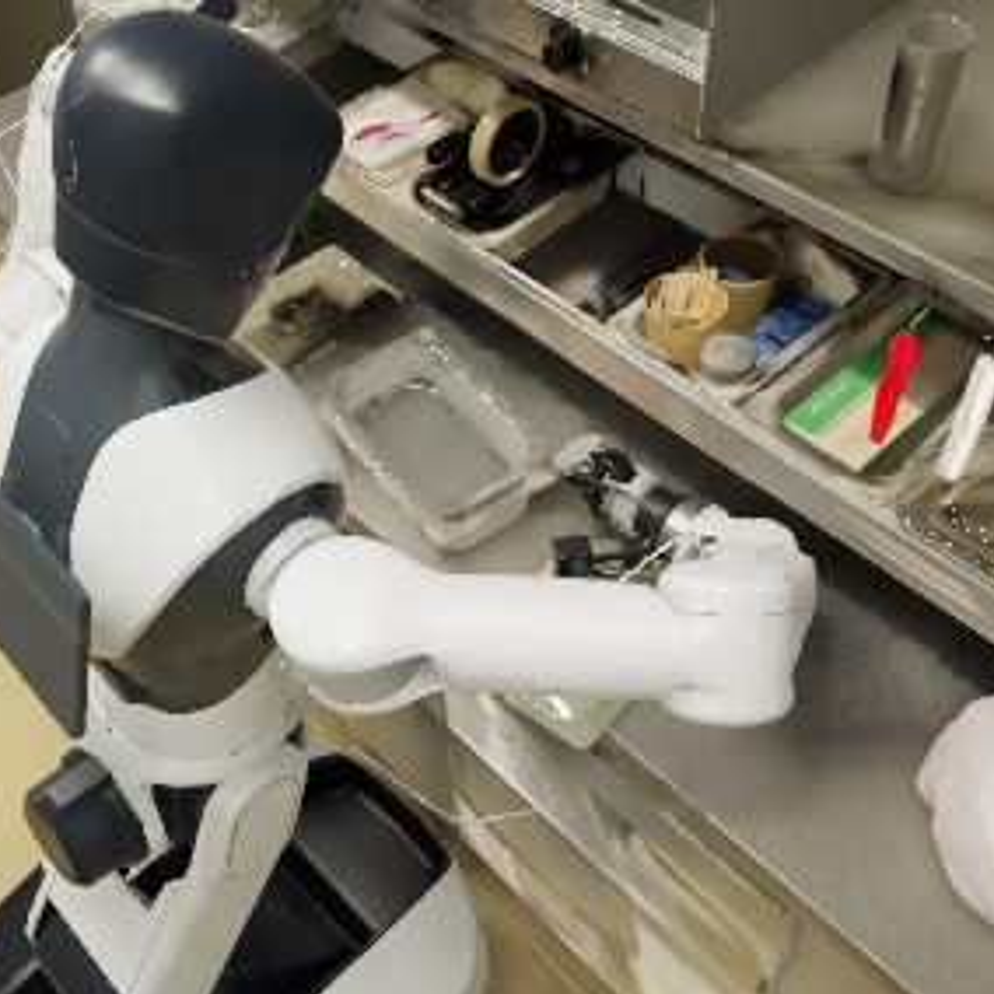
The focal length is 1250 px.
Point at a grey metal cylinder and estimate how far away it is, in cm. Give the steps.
Pixel: (918, 120)
Edge pixels: (885, 91), (951, 108)
Size in pixels = sqrt((951 - 885)^2 + (108 - 91)^2) = 68 px
Real size ≈ 4.8 cm
Depth = focal length * real size / size in pixels = 1250 * 4.8 / 68 = 88.2 cm
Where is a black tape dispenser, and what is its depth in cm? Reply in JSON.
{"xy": [509, 173], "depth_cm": 144.2}
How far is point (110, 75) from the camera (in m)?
0.823
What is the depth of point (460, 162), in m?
1.477
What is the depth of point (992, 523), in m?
1.090
